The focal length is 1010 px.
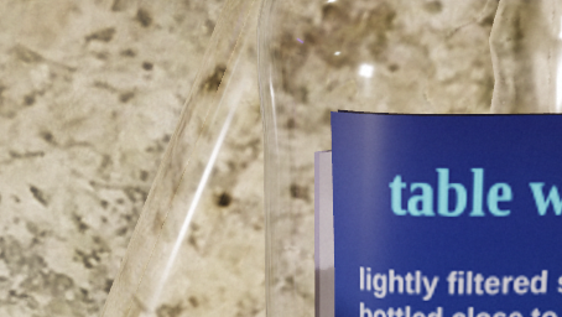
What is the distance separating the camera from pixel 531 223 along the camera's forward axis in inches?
4.48

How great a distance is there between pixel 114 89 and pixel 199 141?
0.379 feet

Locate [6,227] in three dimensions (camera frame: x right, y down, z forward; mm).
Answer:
(-106, 27, 396)

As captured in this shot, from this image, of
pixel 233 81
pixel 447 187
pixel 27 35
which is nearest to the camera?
pixel 447 187

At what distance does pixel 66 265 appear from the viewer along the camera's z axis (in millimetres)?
403

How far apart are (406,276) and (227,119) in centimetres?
16.6

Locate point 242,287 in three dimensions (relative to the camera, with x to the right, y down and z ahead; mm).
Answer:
(-11, 37, 290)

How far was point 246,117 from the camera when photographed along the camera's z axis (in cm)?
27.7

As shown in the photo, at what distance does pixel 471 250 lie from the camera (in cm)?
11.5

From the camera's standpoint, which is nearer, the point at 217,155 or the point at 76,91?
the point at 217,155

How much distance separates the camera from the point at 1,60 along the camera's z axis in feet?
1.241

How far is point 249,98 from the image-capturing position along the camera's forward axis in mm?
276

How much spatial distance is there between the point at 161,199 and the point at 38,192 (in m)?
0.121

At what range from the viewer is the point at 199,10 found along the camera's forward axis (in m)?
0.383

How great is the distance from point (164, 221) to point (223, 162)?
25mm

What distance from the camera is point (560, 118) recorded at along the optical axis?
11.0cm

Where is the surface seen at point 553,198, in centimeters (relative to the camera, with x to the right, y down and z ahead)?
(3.1, 0.5, 11.3)

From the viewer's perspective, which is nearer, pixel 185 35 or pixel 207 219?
pixel 207 219

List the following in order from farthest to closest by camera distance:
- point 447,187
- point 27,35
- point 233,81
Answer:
point 27,35
point 233,81
point 447,187

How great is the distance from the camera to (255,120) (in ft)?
0.909

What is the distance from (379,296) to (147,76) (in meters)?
0.281

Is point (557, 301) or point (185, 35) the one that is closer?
point (557, 301)
